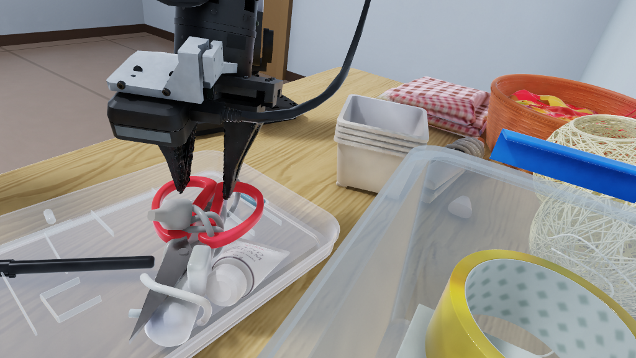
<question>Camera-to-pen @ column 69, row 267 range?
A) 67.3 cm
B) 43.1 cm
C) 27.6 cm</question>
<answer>C</answer>
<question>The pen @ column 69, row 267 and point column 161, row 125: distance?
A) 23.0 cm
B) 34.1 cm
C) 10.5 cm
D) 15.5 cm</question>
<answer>D</answer>
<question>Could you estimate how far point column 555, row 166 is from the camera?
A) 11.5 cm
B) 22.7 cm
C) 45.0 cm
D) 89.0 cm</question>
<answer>B</answer>
